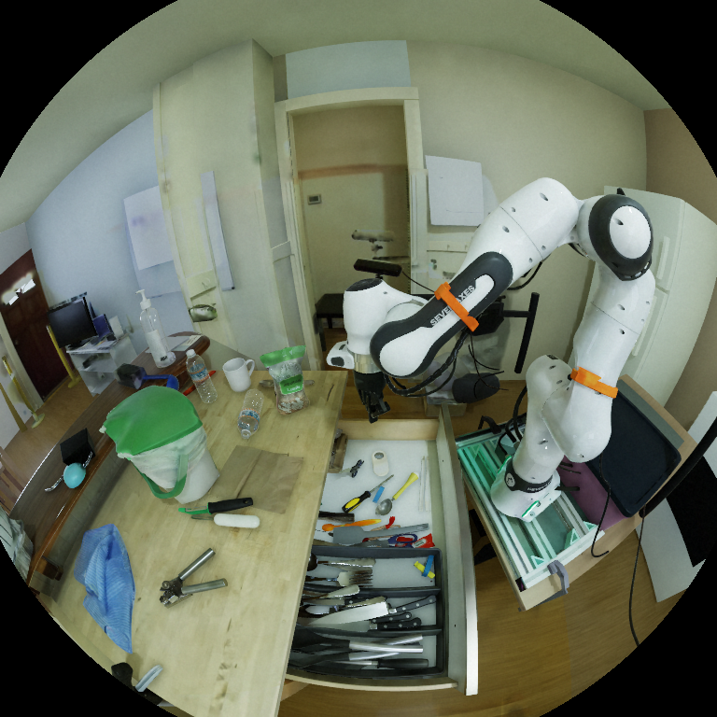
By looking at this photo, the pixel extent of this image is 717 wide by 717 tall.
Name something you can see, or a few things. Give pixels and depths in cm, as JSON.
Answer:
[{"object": "white bucket", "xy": [163, 451], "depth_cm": 42.3}, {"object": "pump bottle", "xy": [162, 346], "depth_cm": 73.9}, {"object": "brown paper", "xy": [274, 478], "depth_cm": 60.2}, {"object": "dark cutlery tray", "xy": [398, 579], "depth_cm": 52.1}, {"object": "large knife", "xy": [351, 615], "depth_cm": 43.7}, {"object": "blue cloth", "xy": [109, 542], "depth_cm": 37.4}]

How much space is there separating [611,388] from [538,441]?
0.671ft

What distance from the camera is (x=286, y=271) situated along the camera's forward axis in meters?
1.757

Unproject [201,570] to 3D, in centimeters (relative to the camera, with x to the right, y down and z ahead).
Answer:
(-32.6, 44.0, 38.8)

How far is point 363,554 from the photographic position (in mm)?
574

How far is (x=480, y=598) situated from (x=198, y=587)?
1.247 m

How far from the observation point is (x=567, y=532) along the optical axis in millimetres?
499

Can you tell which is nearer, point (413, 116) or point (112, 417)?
point (112, 417)

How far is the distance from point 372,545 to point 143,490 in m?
0.642

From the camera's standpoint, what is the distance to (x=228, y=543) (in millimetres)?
452

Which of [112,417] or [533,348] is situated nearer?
[112,417]

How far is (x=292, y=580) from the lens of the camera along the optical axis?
396 millimetres

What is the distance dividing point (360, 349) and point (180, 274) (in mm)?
1784

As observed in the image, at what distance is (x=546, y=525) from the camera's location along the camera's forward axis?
1.770ft

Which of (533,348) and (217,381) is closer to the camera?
(217,381)

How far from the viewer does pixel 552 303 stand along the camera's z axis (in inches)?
70.45

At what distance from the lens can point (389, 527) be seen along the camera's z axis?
25.60 inches

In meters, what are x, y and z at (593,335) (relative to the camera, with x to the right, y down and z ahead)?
(0.376, -0.037, 0.330)
